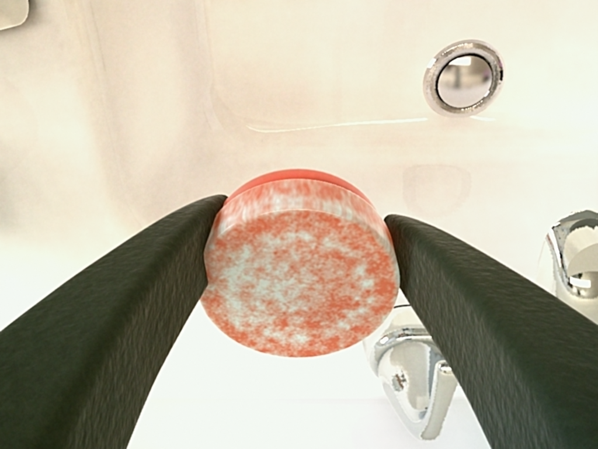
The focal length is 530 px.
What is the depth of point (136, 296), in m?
0.09
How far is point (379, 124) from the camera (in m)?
0.38
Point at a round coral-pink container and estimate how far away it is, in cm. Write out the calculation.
Location: (268, 262)
Endpoints: (203, 254), (399, 273)
Apparent size = sqrt((399 - 203)^2 + (273 - 254)^2) = 197 px
Real size: about 4.6 cm
Depth = focal length * real size / apparent size = 530 * 4.6 / 197 = 12.4 cm
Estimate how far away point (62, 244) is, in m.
0.28
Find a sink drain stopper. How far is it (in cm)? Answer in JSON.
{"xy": [466, 87], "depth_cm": 36.5}
